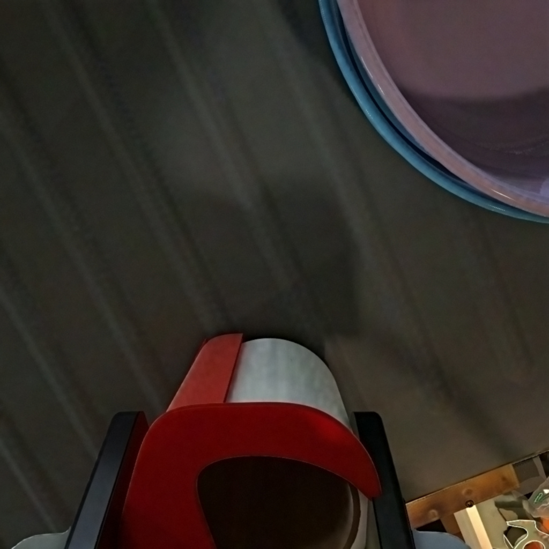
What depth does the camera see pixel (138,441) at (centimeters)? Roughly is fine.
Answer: 10 cm
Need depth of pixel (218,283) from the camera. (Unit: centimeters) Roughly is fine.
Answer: 13 cm
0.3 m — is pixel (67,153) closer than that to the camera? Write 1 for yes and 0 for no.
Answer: 1
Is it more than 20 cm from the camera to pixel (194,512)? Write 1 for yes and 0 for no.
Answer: 0
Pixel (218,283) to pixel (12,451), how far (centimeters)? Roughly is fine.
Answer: 10 cm
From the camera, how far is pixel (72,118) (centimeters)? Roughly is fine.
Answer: 12 cm
